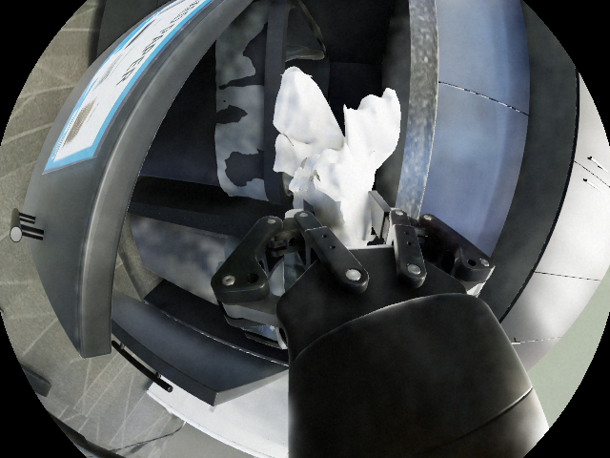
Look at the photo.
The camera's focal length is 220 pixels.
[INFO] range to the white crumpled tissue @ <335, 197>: 11.4 cm
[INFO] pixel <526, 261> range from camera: 52.9 cm
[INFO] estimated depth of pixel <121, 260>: 60.9 cm
